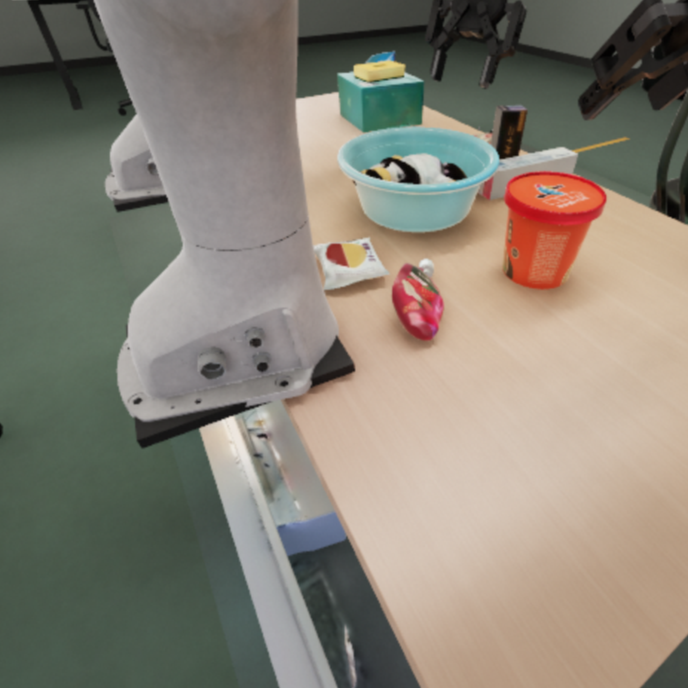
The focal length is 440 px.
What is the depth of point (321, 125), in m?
1.038
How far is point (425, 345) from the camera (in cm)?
48.0
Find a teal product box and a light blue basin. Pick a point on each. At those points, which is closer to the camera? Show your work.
Teal product box: pixel (379, 115), depth: about 98.7 cm
Light blue basin: pixel (410, 210), depth: about 61.7 cm
Compare the depths: 61.7 < 98.7
Closer: light blue basin
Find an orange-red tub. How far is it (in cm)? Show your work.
Position in the image: (526, 262)
Edge pixels: (504, 245), (576, 257)
Span in the image = sqrt((576 - 504)^2 + (257 - 245)^2) = 73 px
True span: about 8.7 cm
Depth = focal length * true span / span in the image = 440 * 8.7 / 73 = 52.4 cm
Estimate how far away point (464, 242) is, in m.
0.640
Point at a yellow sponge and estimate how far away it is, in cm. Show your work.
Position in the image: (379, 69)
Edge pixels: (353, 75), (403, 68)
Span in the image = sqrt((403 - 353)^2 + (75 - 68)^2) = 50 px
True span: about 11.4 cm
Depth = focal length * true span / span in the image = 440 * 11.4 / 50 = 100.3 cm
